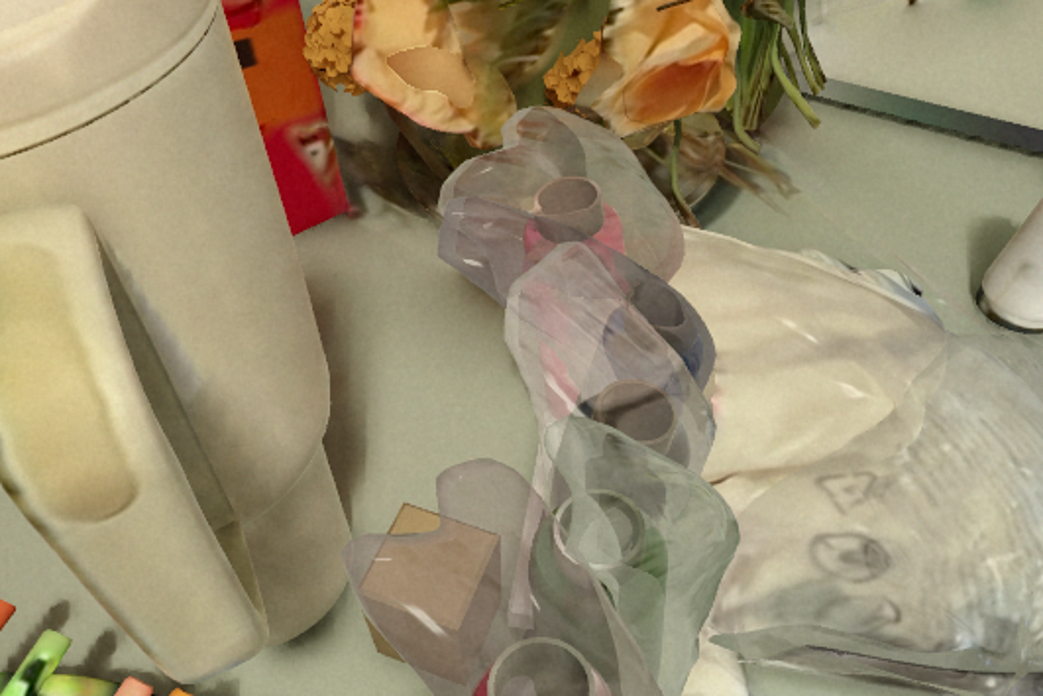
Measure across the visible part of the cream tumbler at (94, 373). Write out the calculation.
Physical size ≈ 12.7 cm
Opposite edges: (8, 153), (214, 676)
Size in pixels = √((214 - 8)² + (676 - 153)²) = 562 px
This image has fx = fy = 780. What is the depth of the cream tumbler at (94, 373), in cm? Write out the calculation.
Depth = focal length × physical size / size in pixels = 780 × 12.7 / 562 = 17.6 cm
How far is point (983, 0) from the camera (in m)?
0.552
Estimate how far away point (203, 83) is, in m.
0.170
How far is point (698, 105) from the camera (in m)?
0.396
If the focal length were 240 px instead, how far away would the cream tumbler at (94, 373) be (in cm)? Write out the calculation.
Depth = focal length × physical size / size in pixels = 240 × 12.7 / 562 = 5.4 cm
